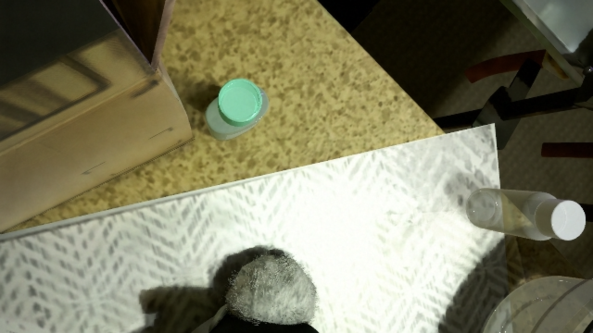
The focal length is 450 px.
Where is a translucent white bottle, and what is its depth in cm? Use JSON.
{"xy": [500, 207], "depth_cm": 32.8}
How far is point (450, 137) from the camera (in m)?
0.37
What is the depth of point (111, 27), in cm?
9.9
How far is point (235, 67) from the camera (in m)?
0.34
